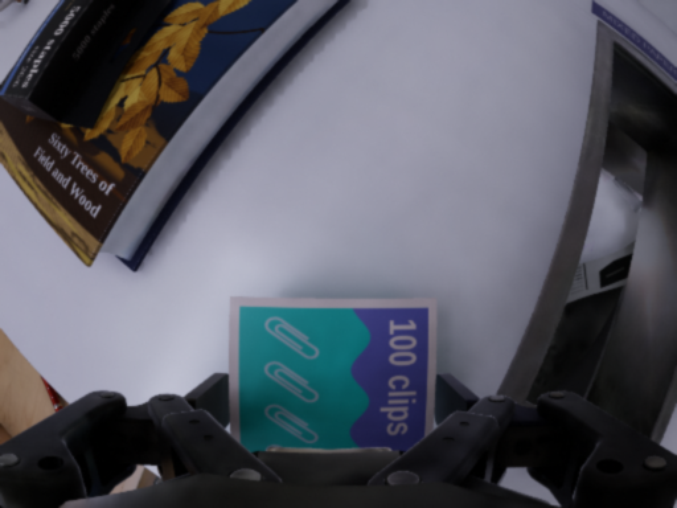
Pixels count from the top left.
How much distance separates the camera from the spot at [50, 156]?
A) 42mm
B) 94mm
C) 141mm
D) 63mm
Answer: C
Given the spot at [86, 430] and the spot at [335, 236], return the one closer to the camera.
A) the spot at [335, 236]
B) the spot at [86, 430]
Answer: B
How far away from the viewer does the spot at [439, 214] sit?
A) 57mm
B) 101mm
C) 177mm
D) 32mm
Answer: C
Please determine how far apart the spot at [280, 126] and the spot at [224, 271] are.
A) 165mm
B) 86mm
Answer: B
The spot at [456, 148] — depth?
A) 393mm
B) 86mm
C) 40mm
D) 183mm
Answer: D
